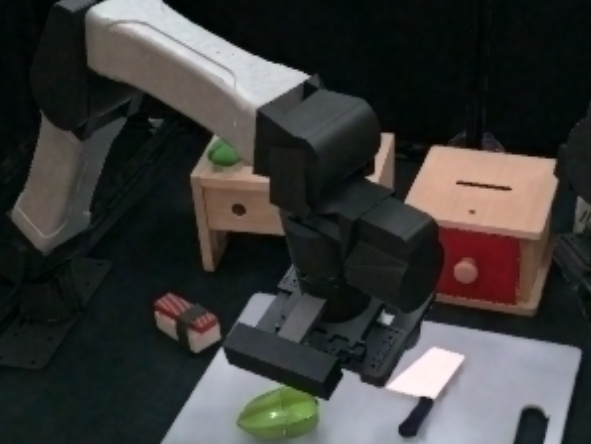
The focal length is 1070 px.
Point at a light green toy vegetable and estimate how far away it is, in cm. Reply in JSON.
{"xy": [294, 421], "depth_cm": 98.6}
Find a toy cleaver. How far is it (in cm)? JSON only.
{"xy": [425, 383], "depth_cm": 105.2}
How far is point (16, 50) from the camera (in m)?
1.434
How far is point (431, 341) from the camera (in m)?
1.109
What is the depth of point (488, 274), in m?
1.125
